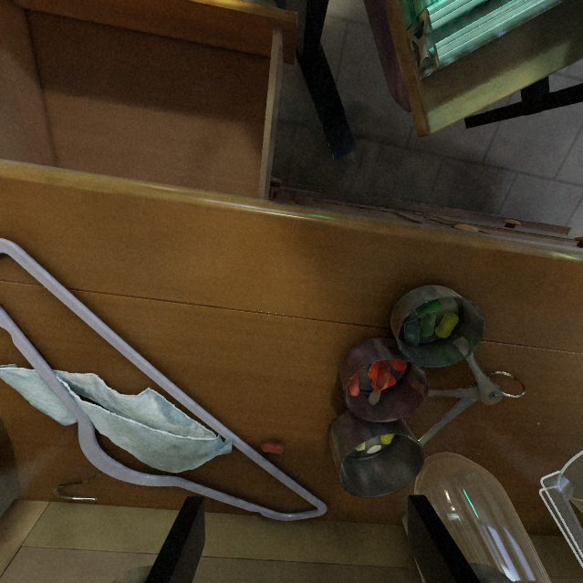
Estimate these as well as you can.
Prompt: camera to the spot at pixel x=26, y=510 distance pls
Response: 32.4 cm.

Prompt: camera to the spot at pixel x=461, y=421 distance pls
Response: 28.7 cm.

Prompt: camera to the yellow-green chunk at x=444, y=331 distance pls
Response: 22.5 cm.

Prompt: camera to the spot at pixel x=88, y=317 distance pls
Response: 22.1 cm.

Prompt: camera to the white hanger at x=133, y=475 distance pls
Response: 30.3 cm.

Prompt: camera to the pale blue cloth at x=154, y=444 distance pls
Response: 25.8 cm.

